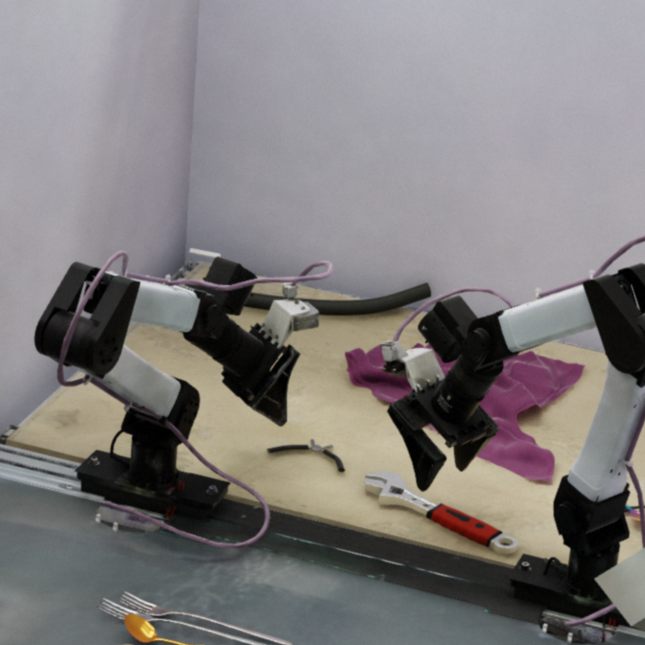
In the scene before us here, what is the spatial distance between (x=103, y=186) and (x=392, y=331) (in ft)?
1.67

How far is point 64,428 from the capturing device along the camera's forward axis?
3.70 m

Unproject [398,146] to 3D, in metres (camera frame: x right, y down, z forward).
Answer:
(0.118, -0.275, 4.099)

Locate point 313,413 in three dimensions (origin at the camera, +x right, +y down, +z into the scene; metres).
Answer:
(-0.013, 0.132, 3.799)

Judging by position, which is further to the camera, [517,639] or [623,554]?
[623,554]

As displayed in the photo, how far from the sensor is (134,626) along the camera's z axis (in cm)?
320.7

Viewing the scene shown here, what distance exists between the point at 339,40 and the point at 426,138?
0.20 meters

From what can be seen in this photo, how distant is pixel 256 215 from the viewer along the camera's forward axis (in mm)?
4235

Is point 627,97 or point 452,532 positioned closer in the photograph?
point 452,532

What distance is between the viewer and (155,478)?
3.49m

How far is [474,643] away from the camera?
325.7cm

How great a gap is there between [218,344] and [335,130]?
703 millimetres

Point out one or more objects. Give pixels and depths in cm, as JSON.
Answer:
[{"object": "dark foam tube", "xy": [424, 289], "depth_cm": 413.5}, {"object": "adjustable wrench", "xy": [468, 526], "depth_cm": 349.7}]

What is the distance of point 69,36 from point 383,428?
71.4 centimetres

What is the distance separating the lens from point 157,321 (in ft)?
11.06

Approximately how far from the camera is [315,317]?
357.6cm

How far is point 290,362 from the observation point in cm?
357.5

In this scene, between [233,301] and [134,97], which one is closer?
[233,301]
